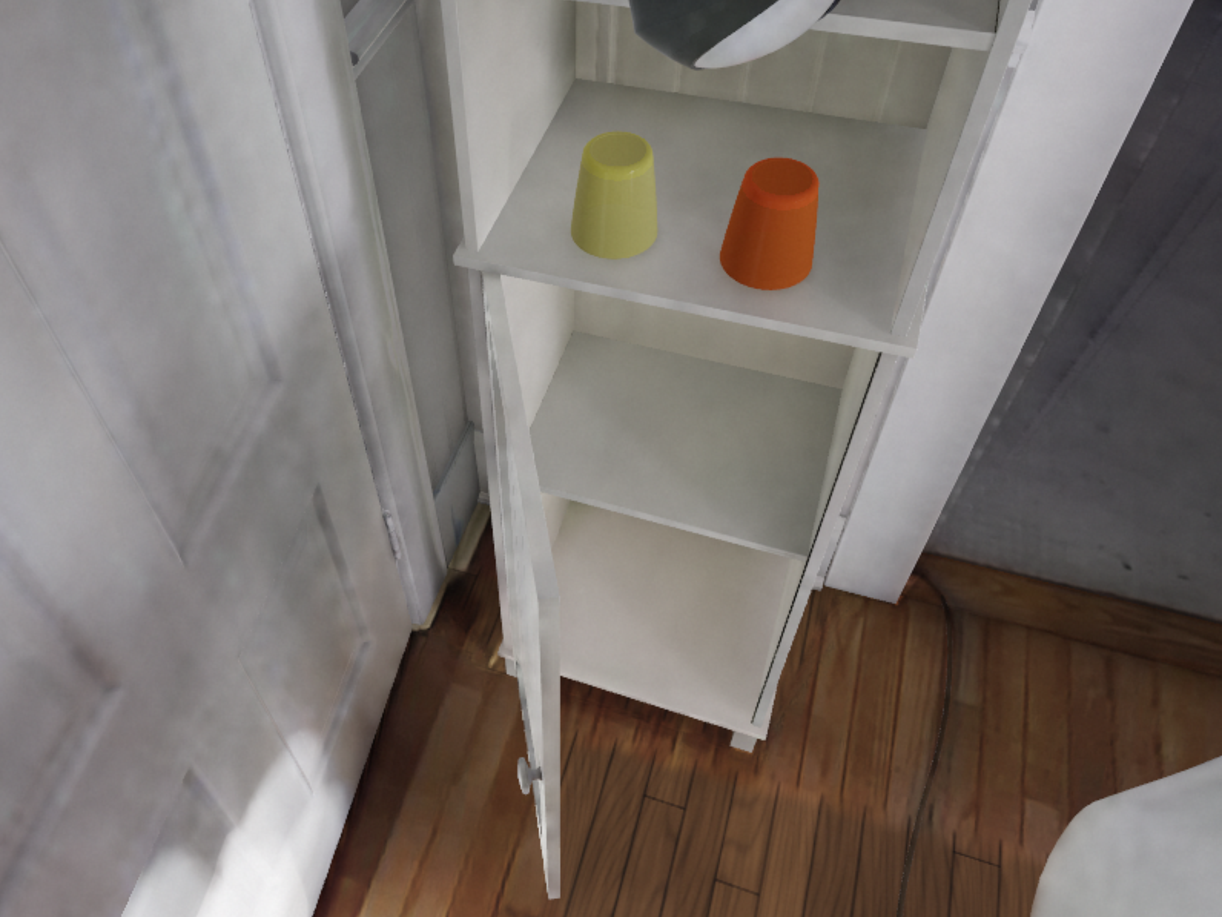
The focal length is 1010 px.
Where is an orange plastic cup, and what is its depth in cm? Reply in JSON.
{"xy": [777, 200], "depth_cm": 77.3}
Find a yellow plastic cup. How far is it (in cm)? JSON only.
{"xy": [610, 221], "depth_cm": 84.0}
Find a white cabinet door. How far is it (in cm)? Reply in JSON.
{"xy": [533, 538], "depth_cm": 70.7}
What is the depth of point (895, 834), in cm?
134.4
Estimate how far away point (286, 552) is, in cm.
104.2
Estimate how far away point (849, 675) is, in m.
1.50
